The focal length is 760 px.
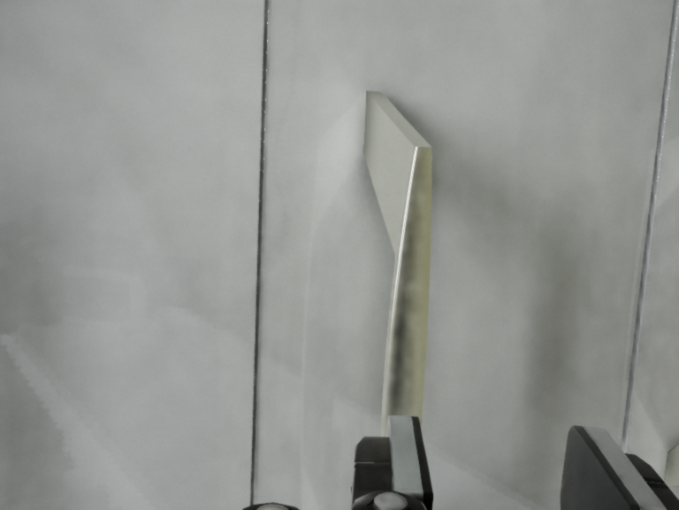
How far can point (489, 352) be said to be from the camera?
0.290 metres

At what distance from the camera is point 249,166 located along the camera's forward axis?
0.217 m

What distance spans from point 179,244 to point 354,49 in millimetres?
81

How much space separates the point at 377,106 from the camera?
0.232 meters

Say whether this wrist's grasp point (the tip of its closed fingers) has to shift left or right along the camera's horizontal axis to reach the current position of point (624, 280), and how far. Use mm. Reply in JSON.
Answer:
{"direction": "right", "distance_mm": 92}

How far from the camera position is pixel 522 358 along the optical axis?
30.1 centimetres

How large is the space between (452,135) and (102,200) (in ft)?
0.402

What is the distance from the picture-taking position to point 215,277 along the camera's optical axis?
0.217 m

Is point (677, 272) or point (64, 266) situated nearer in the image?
point (64, 266)

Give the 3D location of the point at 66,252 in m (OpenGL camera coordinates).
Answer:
(-0.069, 0.001, -0.192)

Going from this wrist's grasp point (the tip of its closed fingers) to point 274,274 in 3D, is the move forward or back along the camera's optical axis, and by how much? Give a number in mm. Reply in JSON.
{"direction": "forward", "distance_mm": 65}

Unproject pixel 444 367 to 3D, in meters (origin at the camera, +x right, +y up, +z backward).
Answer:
(0.038, -0.041, -0.277)

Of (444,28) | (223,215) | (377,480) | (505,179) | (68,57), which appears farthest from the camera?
(505,179)

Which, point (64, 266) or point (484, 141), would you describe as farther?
point (484, 141)

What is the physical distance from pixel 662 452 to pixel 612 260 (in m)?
0.114

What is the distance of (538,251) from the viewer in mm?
296

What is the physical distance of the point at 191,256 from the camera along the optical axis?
0.212 metres

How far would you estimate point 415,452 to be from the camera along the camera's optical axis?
14.2 centimetres

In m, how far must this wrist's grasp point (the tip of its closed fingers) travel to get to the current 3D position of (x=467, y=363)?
0.120

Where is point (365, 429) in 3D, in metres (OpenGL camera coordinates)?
(0.009, -0.060, -0.261)

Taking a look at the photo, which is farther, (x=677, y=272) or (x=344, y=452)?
(x=677, y=272)

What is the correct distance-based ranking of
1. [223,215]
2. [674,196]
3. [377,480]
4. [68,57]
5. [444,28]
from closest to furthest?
[377,480] < [68,57] < [223,215] < [444,28] < [674,196]

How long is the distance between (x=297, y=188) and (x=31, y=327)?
3.33 inches

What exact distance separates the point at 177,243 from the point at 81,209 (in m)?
0.028

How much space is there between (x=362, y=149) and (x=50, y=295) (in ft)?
0.339

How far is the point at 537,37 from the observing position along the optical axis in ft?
0.904

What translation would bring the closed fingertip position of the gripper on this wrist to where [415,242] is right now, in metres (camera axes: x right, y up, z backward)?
(-0.010, 0.049, -0.059)
